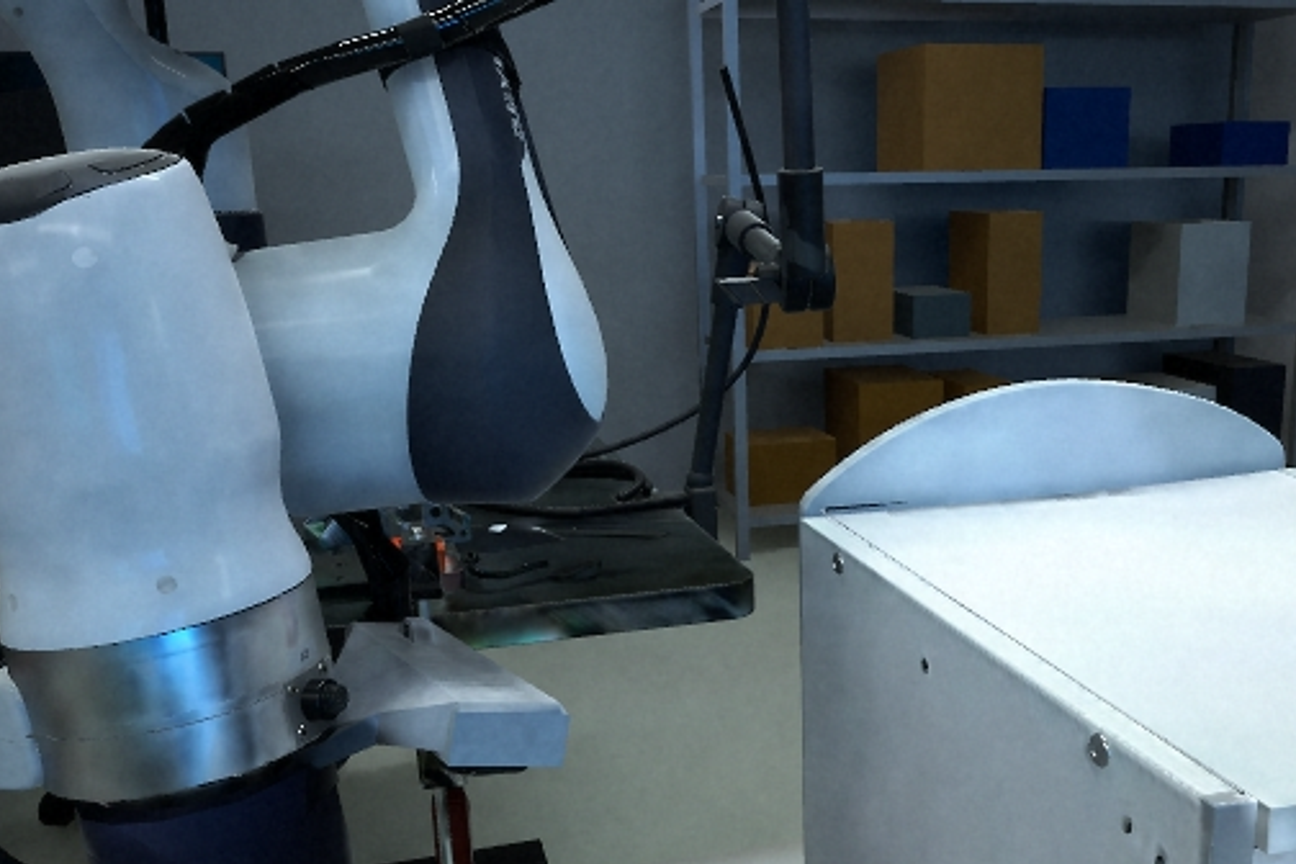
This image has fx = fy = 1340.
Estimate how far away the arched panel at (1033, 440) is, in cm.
62.3
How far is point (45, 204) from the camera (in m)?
0.347
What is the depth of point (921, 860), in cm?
48.0
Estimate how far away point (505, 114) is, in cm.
45.3
